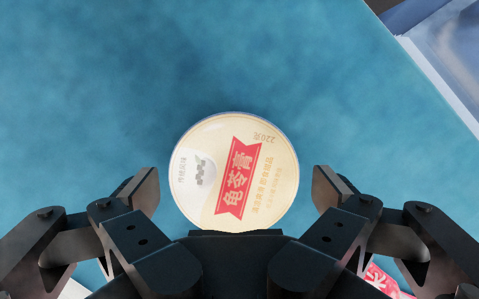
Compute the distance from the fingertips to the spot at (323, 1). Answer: 134 millimeters.
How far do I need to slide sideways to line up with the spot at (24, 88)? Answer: 152 millimeters to the left.
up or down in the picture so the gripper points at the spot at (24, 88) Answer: Up.
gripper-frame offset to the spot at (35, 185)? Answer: 156 millimeters to the left, 28 millimeters down and 49 millimeters forward.
